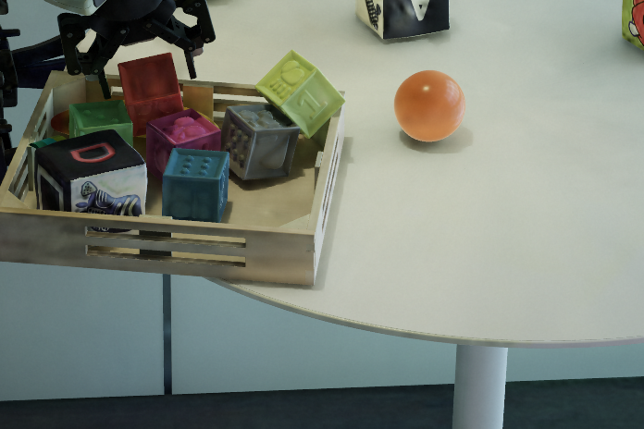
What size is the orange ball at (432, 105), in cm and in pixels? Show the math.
True span ~ 7.2 cm
Edge pixels: (393, 105), (465, 105)
Span in the image = 465 - 393 = 72 px
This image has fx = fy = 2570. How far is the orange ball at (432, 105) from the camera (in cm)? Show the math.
Depth = focal length * true span / span in the image = 2570 * 7.2 / 72 = 257.0 cm
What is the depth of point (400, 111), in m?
2.566
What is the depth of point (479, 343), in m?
2.279
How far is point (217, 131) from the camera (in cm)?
247.9
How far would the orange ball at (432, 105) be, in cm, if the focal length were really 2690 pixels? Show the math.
Depth = focal length * true span / span in the image = 2690 * 7.2 / 72 = 269.0 cm
